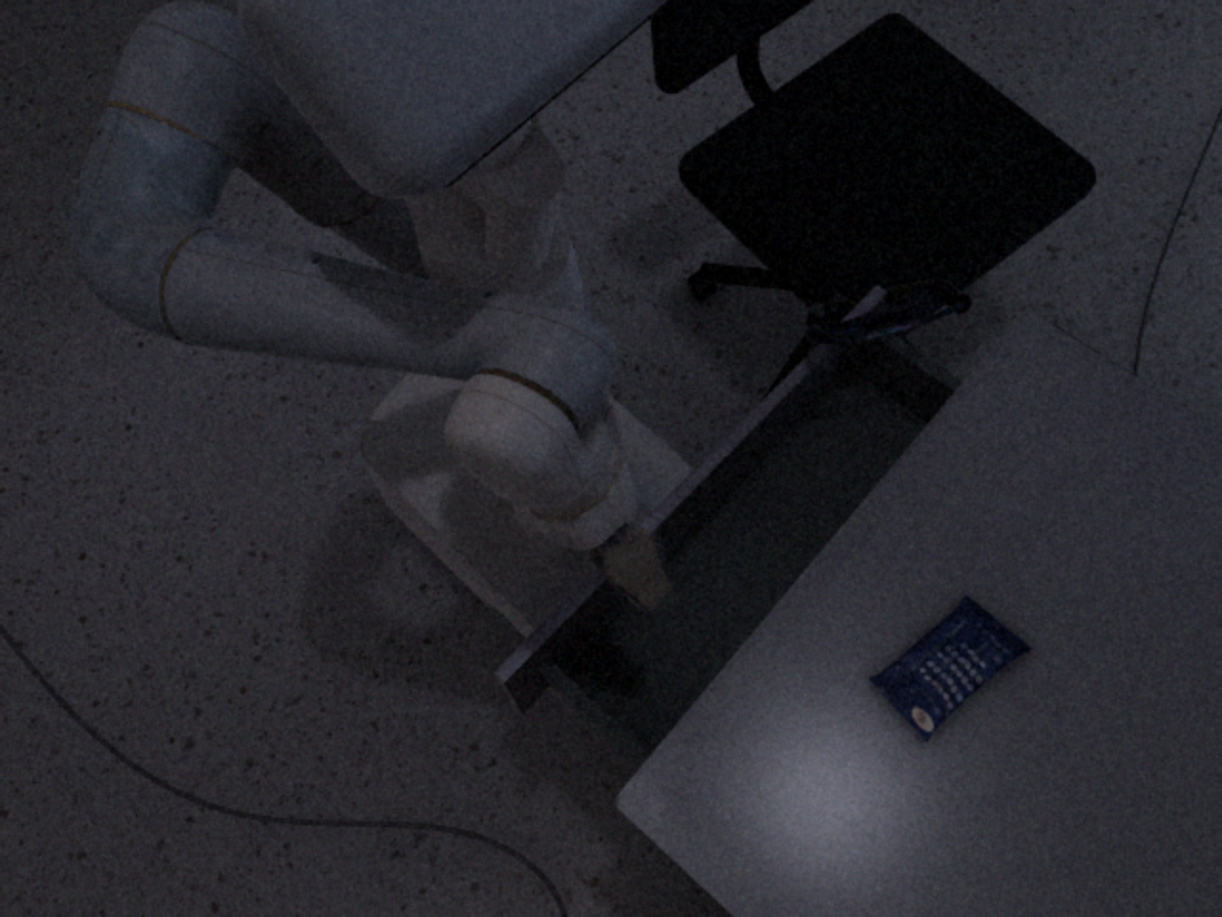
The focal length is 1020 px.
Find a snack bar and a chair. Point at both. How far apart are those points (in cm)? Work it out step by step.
Snack bar: pixel (986, 644), depth ~ 85.3 cm
Chair: pixel (909, 205), depth ~ 147.4 cm
Gap in the image plane ~ 53.3 cm
Depth gap = 147.4 - 85.3 = 62.1 cm
Total distance = sqrt(gap in the image plane**2 + depth gap**2) = sqrt(53.3**2 + 62.1**2) = 81.8 cm
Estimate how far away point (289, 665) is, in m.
1.80
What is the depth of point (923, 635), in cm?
87.6
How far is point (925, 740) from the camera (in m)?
0.84
